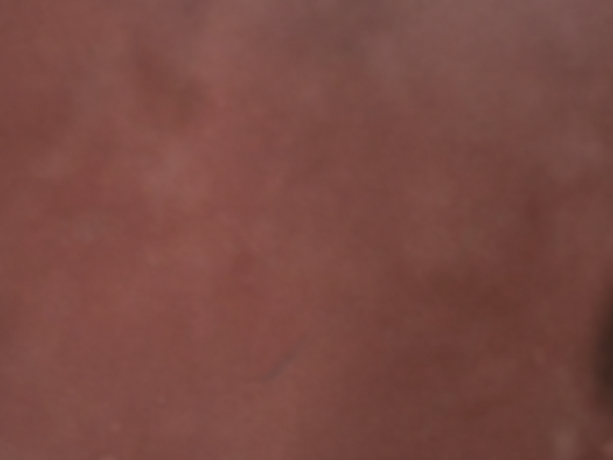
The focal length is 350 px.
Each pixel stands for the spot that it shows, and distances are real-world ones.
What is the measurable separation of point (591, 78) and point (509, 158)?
0.027 meters

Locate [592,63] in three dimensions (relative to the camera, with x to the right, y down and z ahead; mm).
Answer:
(69, -40, 73)

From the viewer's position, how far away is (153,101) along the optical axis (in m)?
0.102

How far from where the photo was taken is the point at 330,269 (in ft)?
0.298

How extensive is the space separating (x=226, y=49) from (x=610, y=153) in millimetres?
97

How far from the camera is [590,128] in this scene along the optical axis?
7.3cm

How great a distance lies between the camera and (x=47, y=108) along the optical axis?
10.9cm

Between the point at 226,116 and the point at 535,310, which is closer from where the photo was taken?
the point at 535,310

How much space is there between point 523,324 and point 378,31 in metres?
0.081

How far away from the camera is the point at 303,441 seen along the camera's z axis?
0.306 feet

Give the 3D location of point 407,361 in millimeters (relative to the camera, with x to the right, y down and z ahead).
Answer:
(27, 35, 86)

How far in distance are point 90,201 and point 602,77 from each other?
0.130 metres

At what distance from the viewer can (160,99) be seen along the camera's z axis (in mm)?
101

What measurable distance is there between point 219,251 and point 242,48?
4.9 centimetres

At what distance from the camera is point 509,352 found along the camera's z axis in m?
0.078

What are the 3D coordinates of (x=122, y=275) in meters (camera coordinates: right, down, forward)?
(-0.043, 0.013, 0.105)

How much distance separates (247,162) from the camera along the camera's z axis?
0.096m

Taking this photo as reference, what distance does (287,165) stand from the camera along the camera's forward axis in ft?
0.306

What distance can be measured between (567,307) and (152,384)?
11.2 cm
